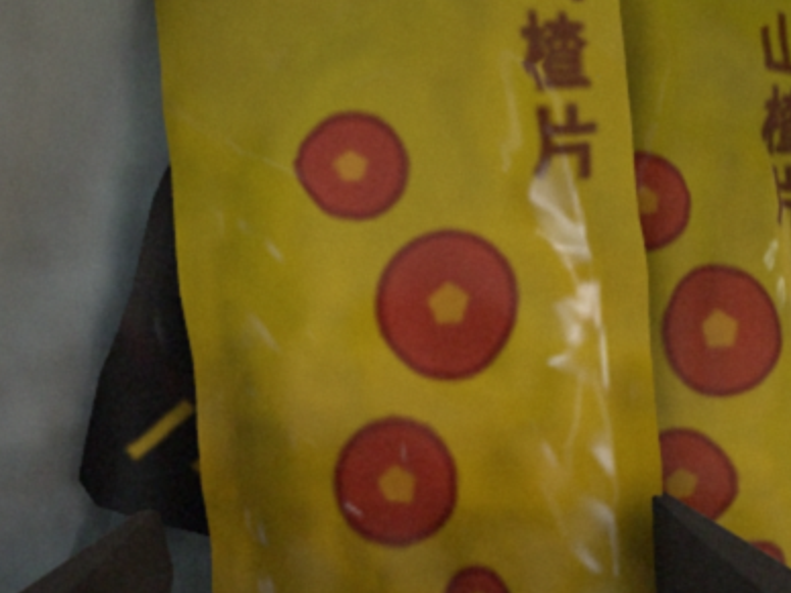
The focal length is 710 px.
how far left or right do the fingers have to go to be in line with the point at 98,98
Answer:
Left by 47 millimeters
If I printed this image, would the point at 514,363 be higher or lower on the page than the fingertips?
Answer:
Higher
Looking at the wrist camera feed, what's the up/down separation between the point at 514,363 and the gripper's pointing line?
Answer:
Up by 26 millimeters
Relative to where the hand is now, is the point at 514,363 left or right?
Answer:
Right
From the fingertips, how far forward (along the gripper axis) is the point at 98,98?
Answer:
Approximately 31 millimeters
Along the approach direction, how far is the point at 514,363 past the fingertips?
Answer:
Approximately 8 millimeters
